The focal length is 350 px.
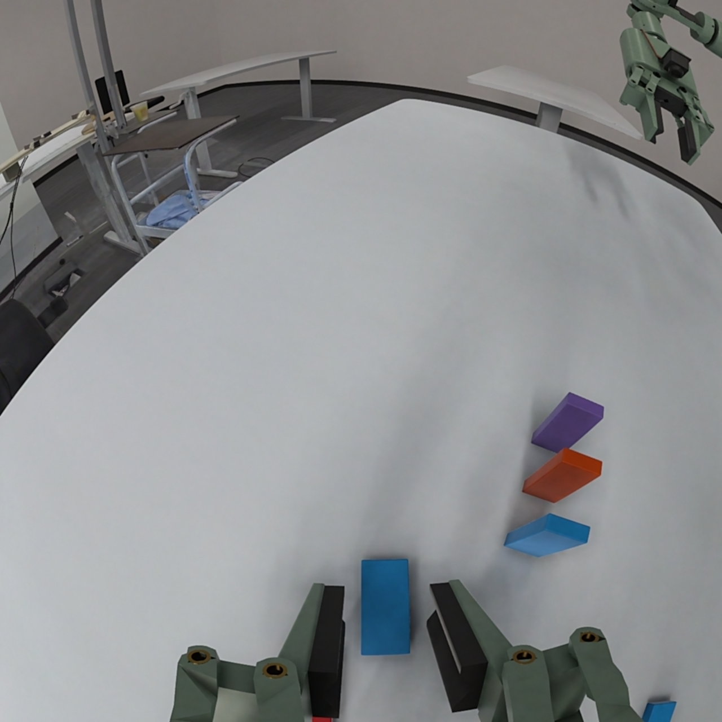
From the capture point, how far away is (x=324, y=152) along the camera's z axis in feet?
1.342

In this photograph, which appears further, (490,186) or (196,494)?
(490,186)

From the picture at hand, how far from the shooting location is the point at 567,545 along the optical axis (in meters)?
0.112

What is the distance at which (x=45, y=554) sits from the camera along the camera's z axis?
0.125 m

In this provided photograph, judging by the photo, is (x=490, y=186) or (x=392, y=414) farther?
(x=490, y=186)

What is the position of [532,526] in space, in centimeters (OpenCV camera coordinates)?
(6.9, 6.7, 12.1)

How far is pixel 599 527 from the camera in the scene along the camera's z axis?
0.473 feet

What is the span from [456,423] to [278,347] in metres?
0.114

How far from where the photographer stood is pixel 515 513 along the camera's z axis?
15.3 centimetres

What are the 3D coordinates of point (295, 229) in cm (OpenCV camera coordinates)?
(-5.8, -11.5, 29.2)

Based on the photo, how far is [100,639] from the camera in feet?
0.341

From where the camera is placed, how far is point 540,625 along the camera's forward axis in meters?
0.118

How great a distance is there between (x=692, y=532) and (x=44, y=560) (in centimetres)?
38.9

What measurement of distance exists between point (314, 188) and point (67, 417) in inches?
12.28

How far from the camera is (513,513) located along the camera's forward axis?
153 mm

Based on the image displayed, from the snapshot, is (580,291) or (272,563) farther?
(580,291)

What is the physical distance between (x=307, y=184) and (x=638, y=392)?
0.365 m

